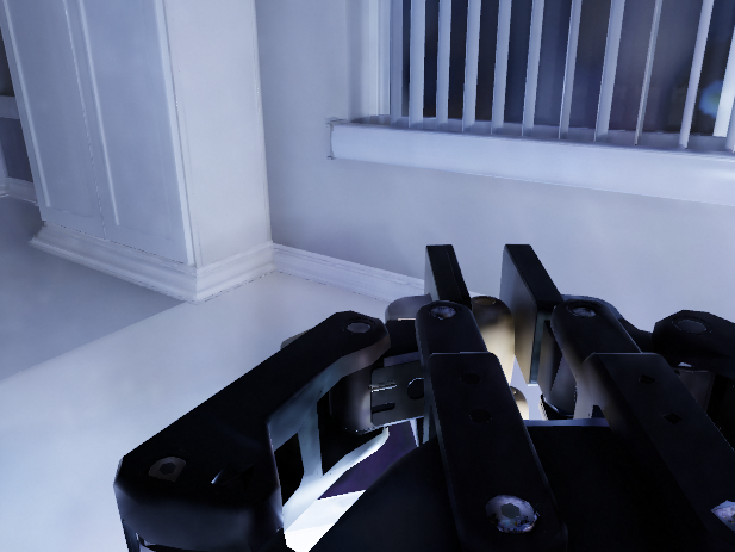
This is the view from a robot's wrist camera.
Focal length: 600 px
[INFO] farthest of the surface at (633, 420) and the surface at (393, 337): The surface at (393, 337)
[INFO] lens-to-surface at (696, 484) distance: 7.5 cm
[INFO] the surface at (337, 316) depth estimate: 12.2 cm
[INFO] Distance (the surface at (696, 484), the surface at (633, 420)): 1.3 cm
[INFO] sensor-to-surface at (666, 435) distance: 8.3 cm
